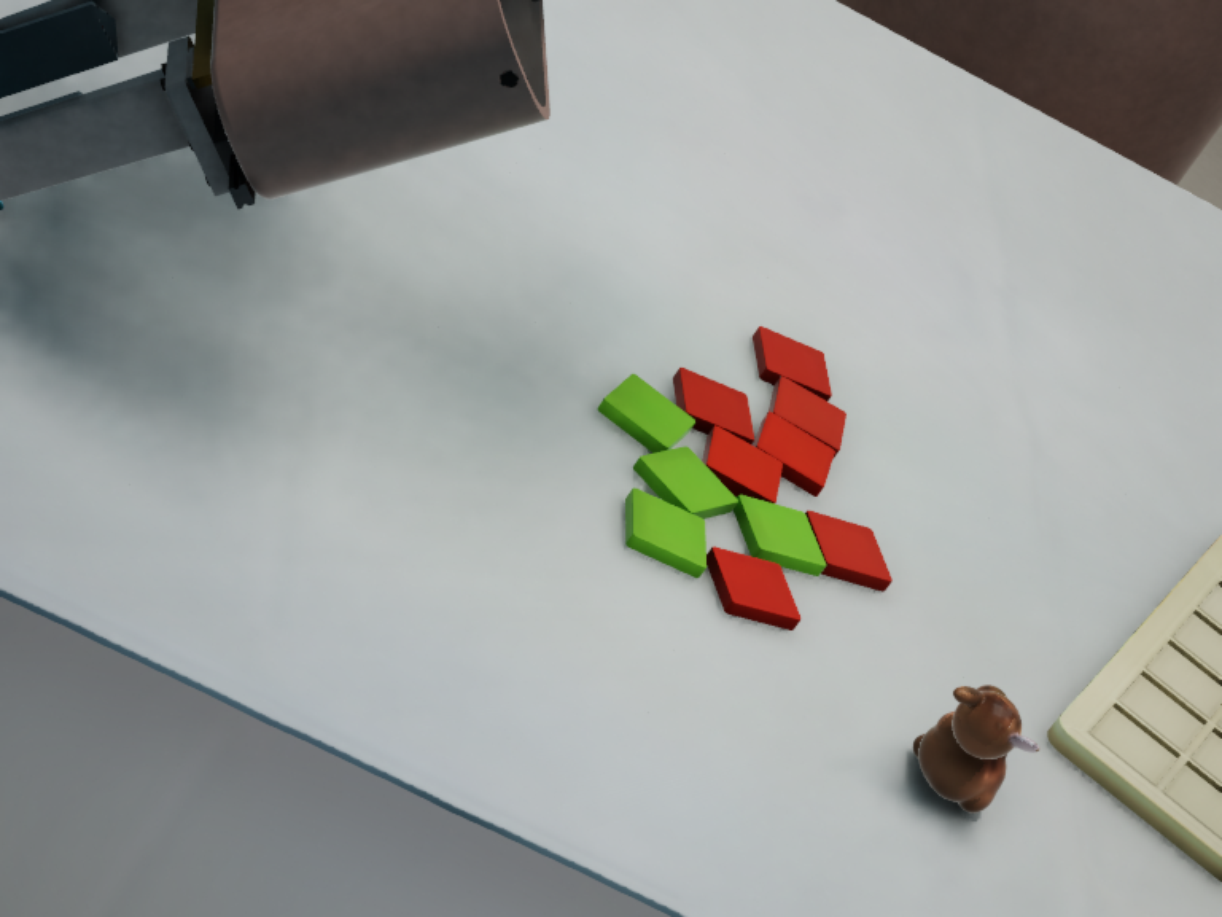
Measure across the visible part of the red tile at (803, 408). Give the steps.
Actual size ≈ 2.8 cm
Edges: (773, 387), (842, 435)
Apparent size = √((842 - 773)² + (435 - 387)²) = 84 px
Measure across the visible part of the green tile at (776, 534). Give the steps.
Actual size ≈ 2.7 cm
Edges: (738, 523), (819, 547)
Apparent size = √((819 - 738)² + (547 - 523)²) = 84 px
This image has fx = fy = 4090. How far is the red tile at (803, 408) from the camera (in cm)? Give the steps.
Depth = focal length · actual size / apparent size = 4090 · 2.8 / 84 = 136.3 cm
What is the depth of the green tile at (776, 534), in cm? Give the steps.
Depth = focal length · actual size / apparent size = 4090 · 2.7 / 84 = 131.5 cm
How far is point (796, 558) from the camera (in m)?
1.27
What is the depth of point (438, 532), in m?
1.19
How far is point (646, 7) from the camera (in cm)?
152.4
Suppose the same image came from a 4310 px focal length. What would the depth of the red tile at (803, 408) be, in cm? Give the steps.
Depth = focal length · actual size / apparent size = 4310 · 2.8 / 84 = 143.7 cm
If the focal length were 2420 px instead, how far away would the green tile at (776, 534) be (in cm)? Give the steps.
Depth = focal length · actual size / apparent size = 2420 · 2.7 / 84 = 77.8 cm
